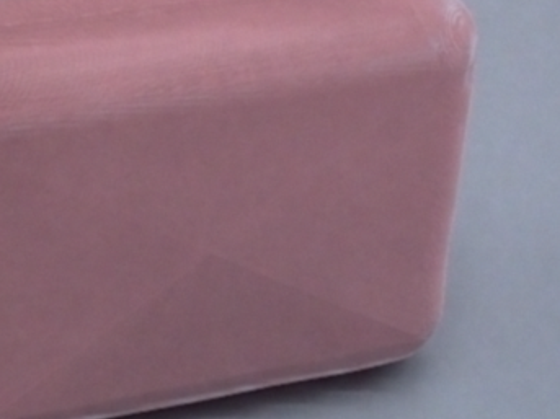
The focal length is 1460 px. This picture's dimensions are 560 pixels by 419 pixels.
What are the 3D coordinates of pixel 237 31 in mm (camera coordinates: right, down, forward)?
(-5, -22, 178)

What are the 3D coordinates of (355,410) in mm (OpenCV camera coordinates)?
(11, 29, 208)

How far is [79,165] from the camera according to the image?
173 mm

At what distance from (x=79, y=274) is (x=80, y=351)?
0.038 ft

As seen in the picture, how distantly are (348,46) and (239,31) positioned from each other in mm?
14

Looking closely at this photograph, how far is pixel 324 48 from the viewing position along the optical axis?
18.0cm

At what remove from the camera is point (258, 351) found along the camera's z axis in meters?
0.20

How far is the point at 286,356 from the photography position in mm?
199

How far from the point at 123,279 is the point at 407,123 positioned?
0.135 feet

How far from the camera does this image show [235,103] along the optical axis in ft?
0.58

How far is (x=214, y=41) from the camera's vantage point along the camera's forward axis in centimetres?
17.6

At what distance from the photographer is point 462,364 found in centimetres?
21.8

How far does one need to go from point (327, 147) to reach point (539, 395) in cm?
5.6

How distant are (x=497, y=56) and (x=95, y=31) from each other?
138mm

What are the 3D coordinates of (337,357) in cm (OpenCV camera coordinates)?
(0.8, 2.1, 20.3)

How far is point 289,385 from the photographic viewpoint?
211 mm

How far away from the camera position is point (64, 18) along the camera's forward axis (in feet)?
0.58
